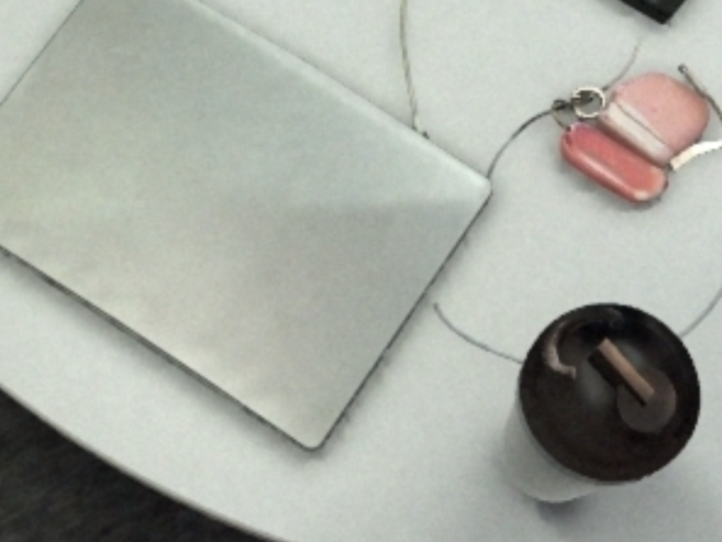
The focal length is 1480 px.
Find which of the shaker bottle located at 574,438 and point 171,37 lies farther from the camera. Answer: point 171,37
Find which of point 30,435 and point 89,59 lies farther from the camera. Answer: point 30,435
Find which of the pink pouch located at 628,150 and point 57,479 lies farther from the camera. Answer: point 57,479
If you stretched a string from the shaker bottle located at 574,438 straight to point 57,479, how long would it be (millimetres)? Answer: 1038 mm
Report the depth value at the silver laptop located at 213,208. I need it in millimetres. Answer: 981 mm
